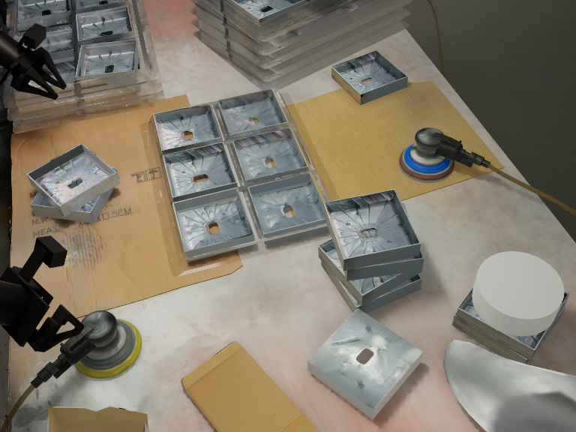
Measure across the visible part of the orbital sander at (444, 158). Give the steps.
True size ≈ 9.6 cm
Opposite edges: (434, 182), (454, 139)
Size in pixels = √((454 - 434)² + (182 - 139)²) = 47 px
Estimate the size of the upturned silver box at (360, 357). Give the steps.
True size ≈ 13.5 cm
Opposite edges: (331, 335), (399, 386)
Size in pixels = √((399 - 331)² + (386 - 335)²) = 85 px
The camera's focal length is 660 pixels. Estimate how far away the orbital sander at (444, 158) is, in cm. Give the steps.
Depth = focal length × true size / size in pixels = 660 × 9.6 / 47 = 134.8 cm
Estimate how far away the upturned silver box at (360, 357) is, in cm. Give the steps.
Depth = focal length × true size / size in pixels = 660 × 13.5 / 85 = 104.8 cm
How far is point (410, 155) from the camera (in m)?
1.365
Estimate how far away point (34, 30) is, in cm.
124.1
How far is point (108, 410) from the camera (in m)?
0.933
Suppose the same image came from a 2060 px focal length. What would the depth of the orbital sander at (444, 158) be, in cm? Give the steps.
Depth = focal length × true size / size in pixels = 2060 × 9.6 / 47 = 420.8 cm
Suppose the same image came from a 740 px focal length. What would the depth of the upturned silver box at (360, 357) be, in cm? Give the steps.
Depth = focal length × true size / size in pixels = 740 × 13.5 / 85 = 117.5 cm
